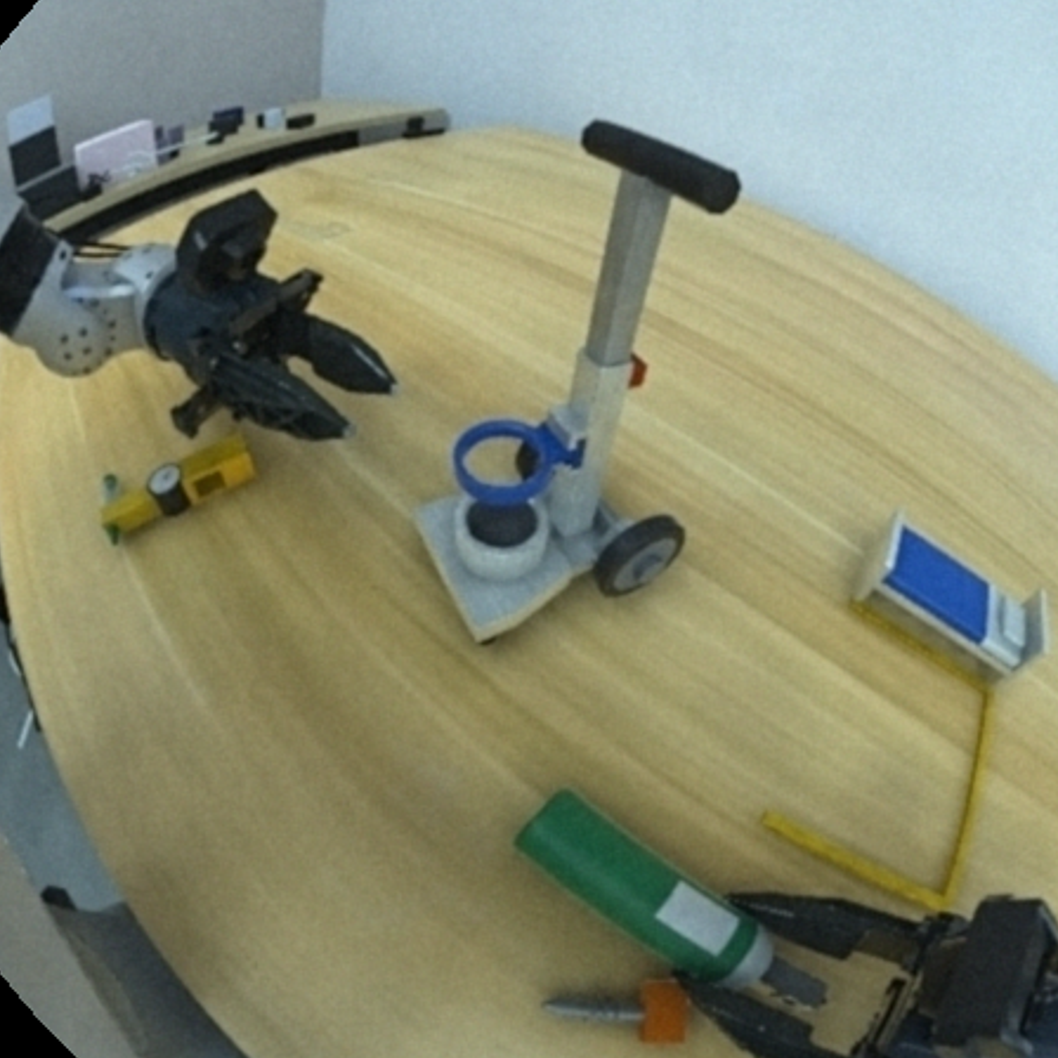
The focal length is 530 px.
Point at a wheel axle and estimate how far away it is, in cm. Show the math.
Pixel: (629, 556)
Edges: (600, 592), (675, 517)
Size in pixels = sqrt((675 - 600)**2 + (592 - 517)**2) = 106 px
Physical size ~ 4.6 cm
Distance = focal length * physical size / size in pixels = 530 * 4.6 / 106 = 23.0 cm
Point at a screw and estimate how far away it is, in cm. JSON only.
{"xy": [662, 1021], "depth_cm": 12.1}
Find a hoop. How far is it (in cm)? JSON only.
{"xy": [475, 435], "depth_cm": 19.8}
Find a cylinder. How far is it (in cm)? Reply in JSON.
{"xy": [565, 837], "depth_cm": 14.6}
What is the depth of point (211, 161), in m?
0.696
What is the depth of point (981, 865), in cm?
17.7
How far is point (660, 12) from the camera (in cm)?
71.5
